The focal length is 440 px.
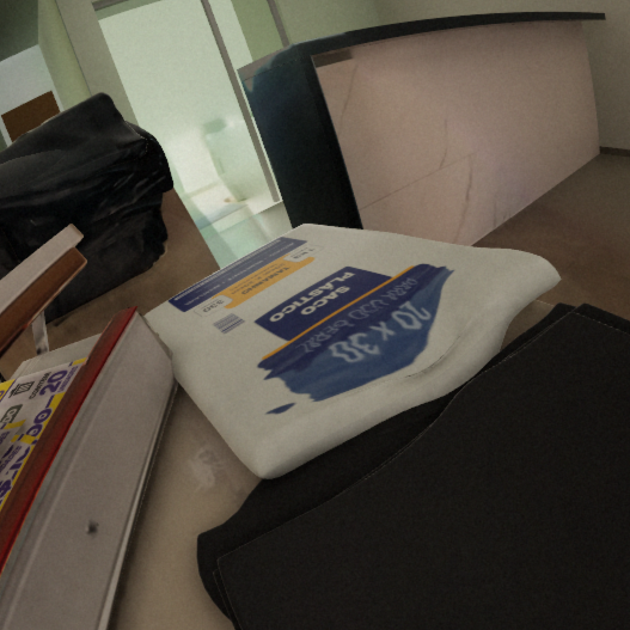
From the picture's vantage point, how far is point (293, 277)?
371mm

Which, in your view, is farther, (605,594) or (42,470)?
(42,470)

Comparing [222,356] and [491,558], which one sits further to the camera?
[222,356]

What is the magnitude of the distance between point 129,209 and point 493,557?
659 millimetres

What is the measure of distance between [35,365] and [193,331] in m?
0.132

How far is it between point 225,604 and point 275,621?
0.101 ft

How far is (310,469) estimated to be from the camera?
207 millimetres

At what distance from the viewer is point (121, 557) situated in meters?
0.182

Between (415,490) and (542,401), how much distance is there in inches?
2.82

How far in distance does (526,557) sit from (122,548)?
0.184 metres

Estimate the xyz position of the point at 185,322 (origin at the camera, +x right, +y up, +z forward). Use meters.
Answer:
(-0.111, -0.006, 0.370)

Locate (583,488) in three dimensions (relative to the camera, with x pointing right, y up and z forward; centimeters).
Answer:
(10.2, -6.4, 13.6)

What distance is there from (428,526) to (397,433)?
68mm

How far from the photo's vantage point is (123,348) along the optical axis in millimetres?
267

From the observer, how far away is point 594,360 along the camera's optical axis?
18.7 cm

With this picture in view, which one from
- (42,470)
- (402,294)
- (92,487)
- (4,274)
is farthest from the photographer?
(4,274)

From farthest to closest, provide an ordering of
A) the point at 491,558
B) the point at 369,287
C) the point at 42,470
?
the point at 369,287, the point at 42,470, the point at 491,558

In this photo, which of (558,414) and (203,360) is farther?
(203,360)

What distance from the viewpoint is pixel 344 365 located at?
249 millimetres

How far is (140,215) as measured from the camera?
0.644 metres

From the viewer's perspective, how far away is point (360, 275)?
0.331 metres

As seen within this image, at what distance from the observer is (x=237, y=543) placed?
7.05 inches

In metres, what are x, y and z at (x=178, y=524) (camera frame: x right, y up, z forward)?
(-0.072, -0.111, 0.209)
